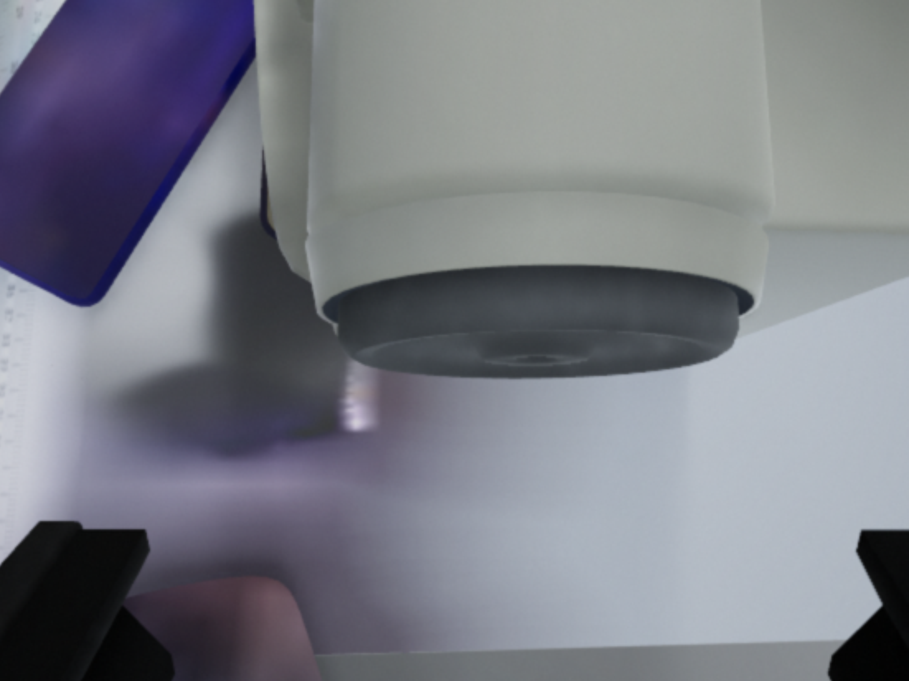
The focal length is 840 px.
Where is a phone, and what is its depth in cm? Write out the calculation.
Position in the image: (68, 124)
Endpoints: (28, 53), (192, 157)
Size in pixels = √((192 − 28)² + (157 − 53)²) = 194 px
Actual size ≈ 7.8 cm
Depth = focal length × actual size / size in pixels = 840 × 7.8 / 194 = 33.8 cm
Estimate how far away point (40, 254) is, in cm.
32.4
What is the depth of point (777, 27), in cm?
17.0
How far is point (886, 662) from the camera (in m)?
0.09
